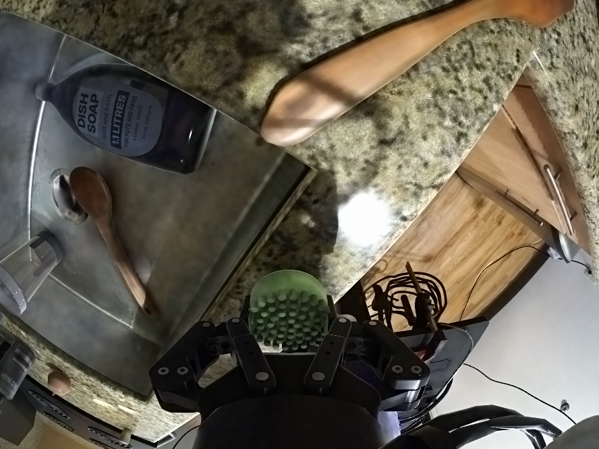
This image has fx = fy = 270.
Could you estimate how far the clear cup at pixel (17, 274) is from the camera?
Answer: 0.254 metres
If you stretched a string from the brown wooden spatula at pixel (367, 58) straight to point (64, 245), how long would it be?
Answer: 0.565 metres
Give the depth of point (480, 225) relative to the camera.
Answer: 1.213 metres
Compute the norm of the vector from the wooden spoon at pixel (96, 207) to the clear cup at pixel (17, 274).
Answer: 0.194 metres
Give me the range from the camera to the wooden spoon at pixel (96, 207).
Answer: 0.328 metres
Does the green scrub brush at pixel (276, 309) lie beyond 0.27 metres of the camera? Yes or no?
Answer: no
How far back from the lens is the brown wooden spatula at pixel (367, 58)?
Answer: 0.135 metres
